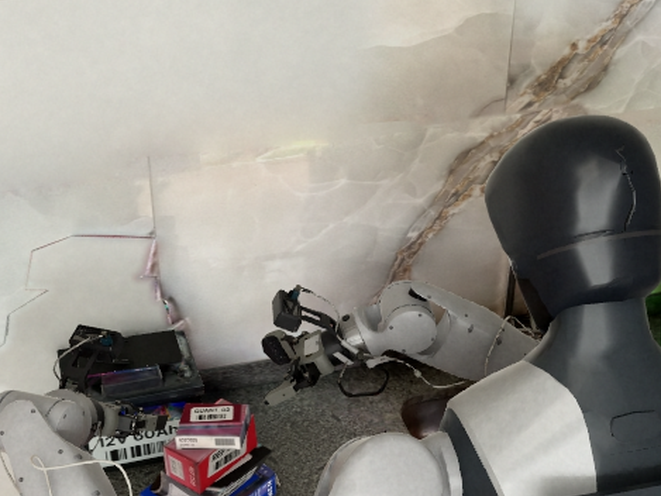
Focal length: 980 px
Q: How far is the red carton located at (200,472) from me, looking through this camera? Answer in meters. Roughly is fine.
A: 1.5 m
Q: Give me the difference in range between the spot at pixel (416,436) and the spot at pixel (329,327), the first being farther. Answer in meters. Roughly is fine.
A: 0.5 m
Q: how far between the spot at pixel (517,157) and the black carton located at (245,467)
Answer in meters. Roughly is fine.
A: 0.7 m
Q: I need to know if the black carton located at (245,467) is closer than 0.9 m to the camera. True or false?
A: false
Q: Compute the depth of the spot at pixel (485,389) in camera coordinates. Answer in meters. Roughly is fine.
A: 1.1 m
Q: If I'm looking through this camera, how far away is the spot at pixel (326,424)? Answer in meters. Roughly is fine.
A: 1.8 m
